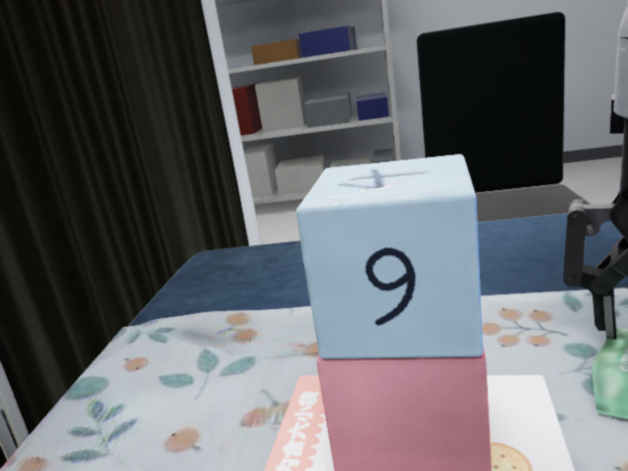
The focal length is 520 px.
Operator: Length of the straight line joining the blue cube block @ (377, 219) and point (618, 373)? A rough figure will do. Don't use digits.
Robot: Twenty-six centimetres
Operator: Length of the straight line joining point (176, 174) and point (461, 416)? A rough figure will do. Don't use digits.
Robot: Eighty centimetres
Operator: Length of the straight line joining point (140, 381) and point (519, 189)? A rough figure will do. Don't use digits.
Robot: One hundred forty-five centimetres
